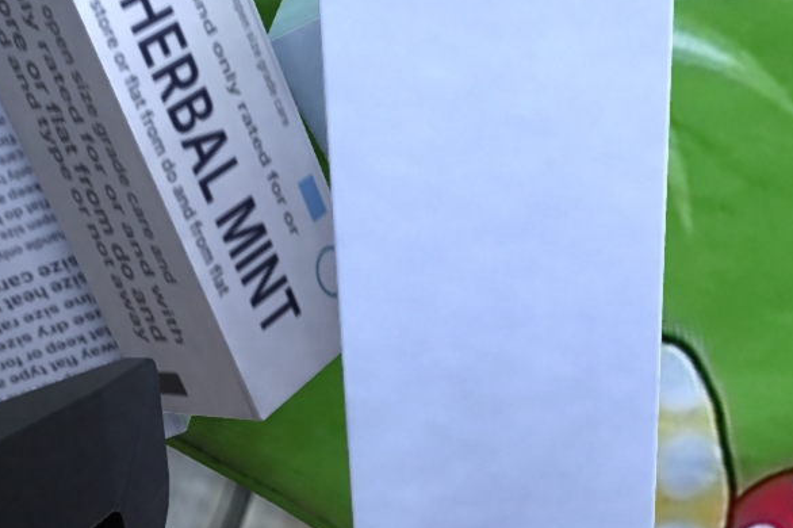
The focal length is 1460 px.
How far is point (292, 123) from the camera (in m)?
0.20
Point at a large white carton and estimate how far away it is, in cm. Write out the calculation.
Position in the image: (508, 368)
Edge pixels: (333, 243), (664, 236)
Size in the image = √((664 − 333)² + (243 − 236)²) = 331 px
Physical size ≈ 3.3 cm
Depth = focal length × physical size ÷ size in the image = 1460 × 3.3 ÷ 331 = 14.6 cm
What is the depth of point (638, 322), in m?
0.15
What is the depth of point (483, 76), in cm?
13.8
